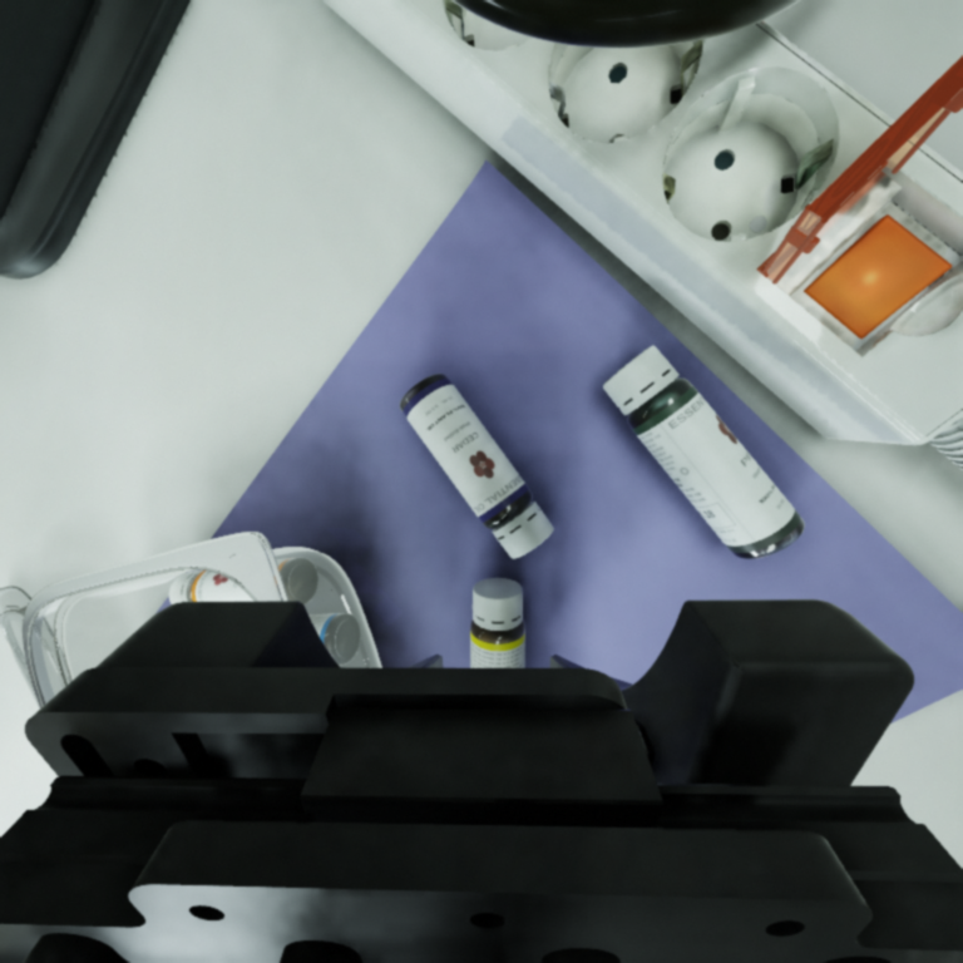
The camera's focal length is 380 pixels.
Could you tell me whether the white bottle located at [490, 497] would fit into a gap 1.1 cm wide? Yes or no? no
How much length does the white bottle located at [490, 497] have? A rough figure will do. 6 cm
